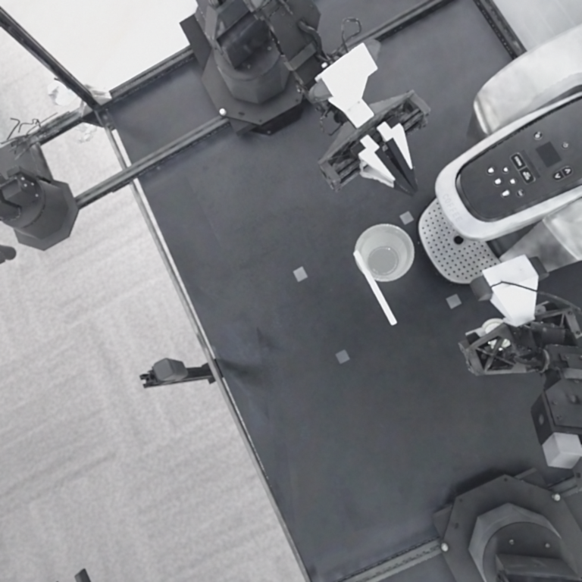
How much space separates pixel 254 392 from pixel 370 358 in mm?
219

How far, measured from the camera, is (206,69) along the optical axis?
92.9 centimetres

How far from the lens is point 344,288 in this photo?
870 mm

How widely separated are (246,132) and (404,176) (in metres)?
0.44

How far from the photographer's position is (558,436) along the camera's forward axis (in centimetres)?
46.3

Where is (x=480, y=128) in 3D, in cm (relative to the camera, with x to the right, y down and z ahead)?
(24.2, -20.8, 61.7)

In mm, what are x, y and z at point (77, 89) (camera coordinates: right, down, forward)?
(-406, -385, 917)

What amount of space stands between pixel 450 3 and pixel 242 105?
438 millimetres

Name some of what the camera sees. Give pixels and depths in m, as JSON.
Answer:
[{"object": "clear cup", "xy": [393, 247], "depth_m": 0.857}, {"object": "perforated tray", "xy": [455, 250], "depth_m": 0.815}]

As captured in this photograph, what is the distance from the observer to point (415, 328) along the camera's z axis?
2.758 feet

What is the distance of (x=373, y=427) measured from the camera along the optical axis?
0.83 metres

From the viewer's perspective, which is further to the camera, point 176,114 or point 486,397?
point 176,114

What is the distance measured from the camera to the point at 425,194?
0.87m

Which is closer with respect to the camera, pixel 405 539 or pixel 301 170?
pixel 405 539

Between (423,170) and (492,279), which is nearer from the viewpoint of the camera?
(492,279)

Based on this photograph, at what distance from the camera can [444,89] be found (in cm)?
88.9

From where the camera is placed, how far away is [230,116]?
0.91 metres

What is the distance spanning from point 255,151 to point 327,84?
0.43m
